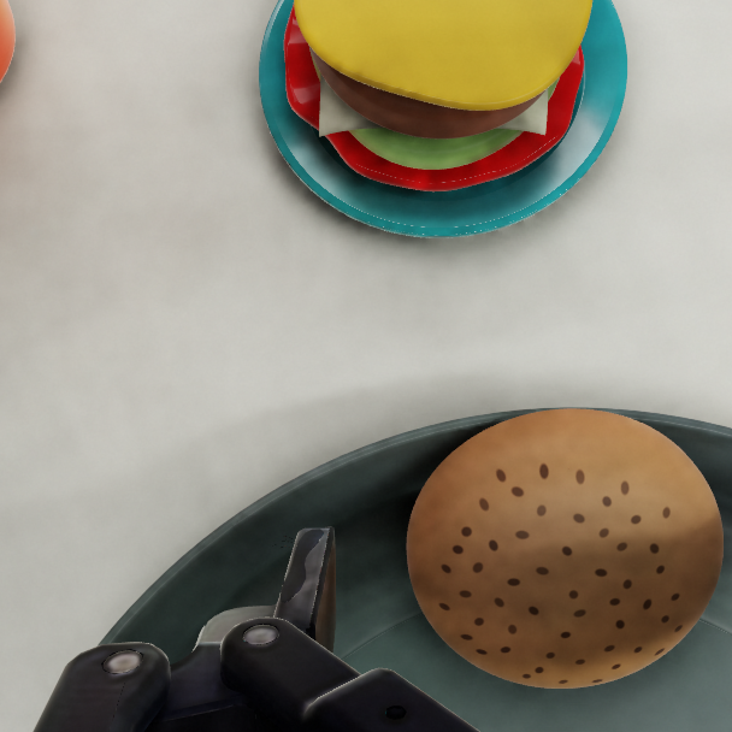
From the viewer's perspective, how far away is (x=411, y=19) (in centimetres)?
17.5

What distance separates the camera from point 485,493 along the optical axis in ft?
0.50

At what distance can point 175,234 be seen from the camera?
0.711 ft

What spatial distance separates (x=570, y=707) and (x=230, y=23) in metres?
0.21

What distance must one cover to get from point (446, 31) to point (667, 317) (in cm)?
9.4

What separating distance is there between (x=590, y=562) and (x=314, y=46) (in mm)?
125

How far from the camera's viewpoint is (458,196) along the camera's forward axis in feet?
0.69

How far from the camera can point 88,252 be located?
216mm

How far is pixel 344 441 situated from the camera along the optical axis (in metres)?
0.20

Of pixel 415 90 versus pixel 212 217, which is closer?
pixel 415 90

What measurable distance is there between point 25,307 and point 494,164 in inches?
5.20

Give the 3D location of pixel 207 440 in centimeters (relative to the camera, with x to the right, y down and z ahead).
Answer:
(-4.2, 2.0, 20.4)

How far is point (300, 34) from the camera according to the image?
0.20 meters

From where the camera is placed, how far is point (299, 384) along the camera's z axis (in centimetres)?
20.7

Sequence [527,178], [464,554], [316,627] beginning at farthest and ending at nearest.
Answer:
[527,178] → [464,554] → [316,627]

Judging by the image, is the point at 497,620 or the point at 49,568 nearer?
the point at 497,620

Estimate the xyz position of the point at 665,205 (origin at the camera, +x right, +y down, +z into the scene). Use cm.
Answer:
(8.3, -4.5, 21.4)
